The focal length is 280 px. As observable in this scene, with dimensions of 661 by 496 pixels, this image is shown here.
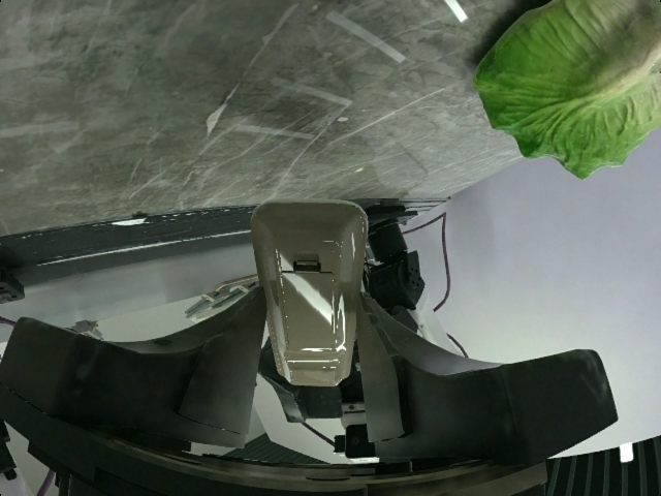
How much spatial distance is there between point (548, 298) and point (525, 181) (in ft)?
0.948

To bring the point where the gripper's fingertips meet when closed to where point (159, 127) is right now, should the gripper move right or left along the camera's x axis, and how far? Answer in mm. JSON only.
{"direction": "left", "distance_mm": 78}

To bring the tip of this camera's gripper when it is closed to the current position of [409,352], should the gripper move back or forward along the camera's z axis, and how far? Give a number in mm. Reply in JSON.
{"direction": "back", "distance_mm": 64}

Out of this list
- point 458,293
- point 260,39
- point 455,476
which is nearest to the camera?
point 455,476

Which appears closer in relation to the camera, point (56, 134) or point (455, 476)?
point (455, 476)

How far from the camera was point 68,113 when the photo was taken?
0.249ft

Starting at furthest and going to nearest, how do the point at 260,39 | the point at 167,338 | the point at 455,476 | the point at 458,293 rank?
the point at 458,293
the point at 260,39
the point at 167,338
the point at 455,476

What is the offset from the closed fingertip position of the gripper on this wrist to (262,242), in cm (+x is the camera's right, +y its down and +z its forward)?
(-1.9, -2.0, -1.9)

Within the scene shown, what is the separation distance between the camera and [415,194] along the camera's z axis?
1.618ft

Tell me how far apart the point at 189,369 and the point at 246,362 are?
0.151 ft

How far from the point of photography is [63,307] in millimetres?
304

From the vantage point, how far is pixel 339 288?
4.86 inches

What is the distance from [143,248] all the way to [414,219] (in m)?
0.692

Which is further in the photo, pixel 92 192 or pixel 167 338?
pixel 92 192

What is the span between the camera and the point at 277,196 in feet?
0.914

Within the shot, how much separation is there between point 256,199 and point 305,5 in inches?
7.83

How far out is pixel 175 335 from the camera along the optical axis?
0.244ft

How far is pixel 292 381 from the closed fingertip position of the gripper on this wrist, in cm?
8.0

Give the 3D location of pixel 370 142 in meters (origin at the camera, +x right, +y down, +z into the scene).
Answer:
(0.034, -0.091, 0.230)

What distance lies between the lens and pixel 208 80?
4.13 inches

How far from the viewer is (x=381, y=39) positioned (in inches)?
4.51

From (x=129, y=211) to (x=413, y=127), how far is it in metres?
0.245

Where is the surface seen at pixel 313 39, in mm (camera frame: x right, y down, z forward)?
(-8, -94, 104)

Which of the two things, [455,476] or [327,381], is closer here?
[455,476]

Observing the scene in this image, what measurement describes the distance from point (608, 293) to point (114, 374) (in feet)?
2.598

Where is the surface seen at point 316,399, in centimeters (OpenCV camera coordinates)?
(-1.5, 16.0, 27.1)

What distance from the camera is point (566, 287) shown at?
50.7cm
